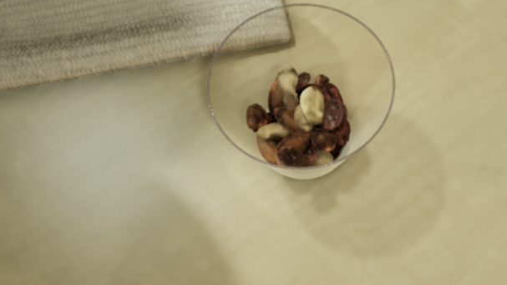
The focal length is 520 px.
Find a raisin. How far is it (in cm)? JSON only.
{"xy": [333, 123], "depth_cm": 27.8}
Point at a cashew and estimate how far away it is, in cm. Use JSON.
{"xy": [266, 130], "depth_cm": 27.8}
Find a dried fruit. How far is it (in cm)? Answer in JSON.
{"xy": [256, 112], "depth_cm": 28.2}
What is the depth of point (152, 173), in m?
0.303
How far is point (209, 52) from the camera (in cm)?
32.3
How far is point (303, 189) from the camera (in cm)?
29.9
